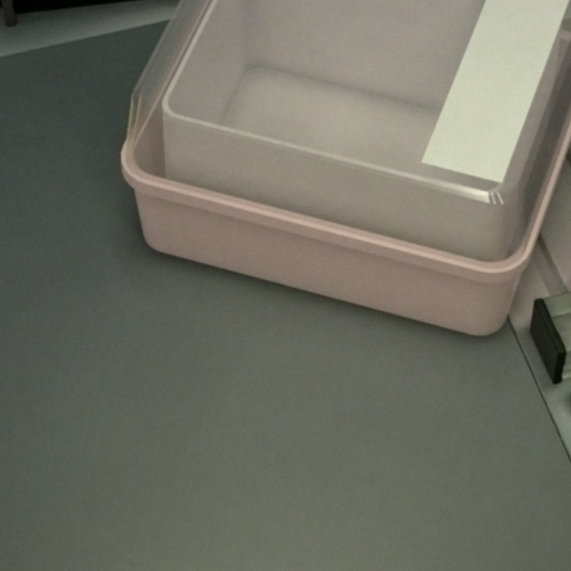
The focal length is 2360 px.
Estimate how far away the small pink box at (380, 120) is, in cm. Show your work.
Real size ≈ 17.8 cm
Endpoints: (149, 59), (561, 168)
Size in the image = √((561 - 149)² + (168 - 59)²) = 426 px
Depth = focal length · real size / size in the image = 2360 · 17.8 / 426 = 98.6 cm
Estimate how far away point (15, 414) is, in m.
0.983
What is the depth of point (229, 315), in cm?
102.0
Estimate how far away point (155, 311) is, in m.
1.020
